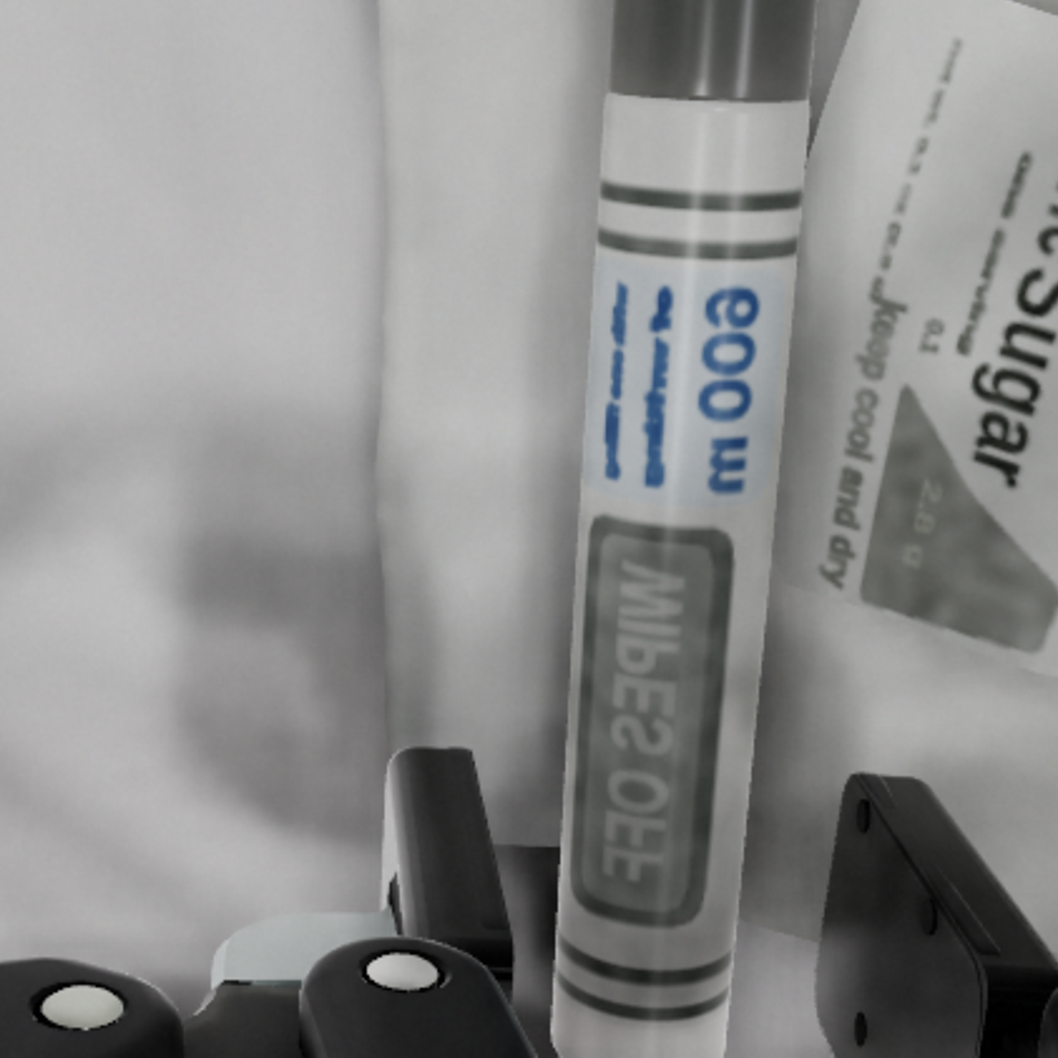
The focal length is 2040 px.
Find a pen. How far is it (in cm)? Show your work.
Position in the image: (689, 493)
Edge pixels: (576, 572), (768, 584)
Size in the image = sqrt((768 - 576)^2 + (584 - 572)^2) = 192 px
Actual size ≈ 1.5 cm
Depth = focal length * actual size / size in the image = 2040 * 1.5 / 192 = 15.9 cm
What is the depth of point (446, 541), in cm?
17.3
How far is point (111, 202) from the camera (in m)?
0.168
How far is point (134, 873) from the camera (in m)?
0.184
